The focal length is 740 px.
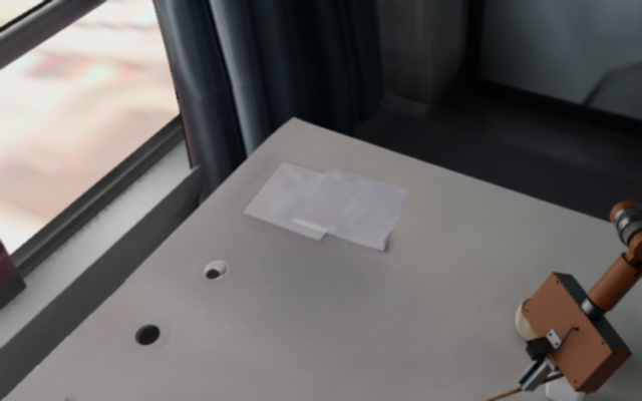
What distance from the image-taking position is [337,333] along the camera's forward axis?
4.656 feet

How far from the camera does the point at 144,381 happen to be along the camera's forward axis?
4.523 feet

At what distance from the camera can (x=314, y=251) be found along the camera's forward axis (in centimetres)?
157.9

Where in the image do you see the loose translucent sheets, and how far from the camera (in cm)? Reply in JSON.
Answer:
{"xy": [292, 209], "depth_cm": 167.7}

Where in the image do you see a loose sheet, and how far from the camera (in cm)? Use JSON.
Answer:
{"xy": [372, 197], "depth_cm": 168.1}

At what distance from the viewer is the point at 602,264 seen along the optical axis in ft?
4.870

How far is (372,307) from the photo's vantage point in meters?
1.457

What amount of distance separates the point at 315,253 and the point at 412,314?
25.8 centimetres

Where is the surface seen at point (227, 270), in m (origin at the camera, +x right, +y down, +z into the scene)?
(-0.197, 0.146, 1.561)

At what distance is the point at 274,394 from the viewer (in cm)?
133.4

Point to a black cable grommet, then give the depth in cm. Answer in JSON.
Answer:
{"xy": [145, 335], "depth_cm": 145.5}

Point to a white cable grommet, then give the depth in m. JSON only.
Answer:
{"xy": [214, 272], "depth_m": 1.560}

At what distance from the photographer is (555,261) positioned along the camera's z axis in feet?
4.924

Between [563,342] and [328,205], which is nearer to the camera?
[563,342]

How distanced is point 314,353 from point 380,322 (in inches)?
5.60

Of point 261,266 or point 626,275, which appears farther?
point 261,266

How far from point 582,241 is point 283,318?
0.634 metres

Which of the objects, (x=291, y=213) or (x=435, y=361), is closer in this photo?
(x=435, y=361)

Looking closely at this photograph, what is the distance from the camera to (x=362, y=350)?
1386 millimetres

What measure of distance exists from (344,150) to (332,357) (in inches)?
23.52

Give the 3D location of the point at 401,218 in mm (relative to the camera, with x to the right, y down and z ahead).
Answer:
(177, 38, 1628)
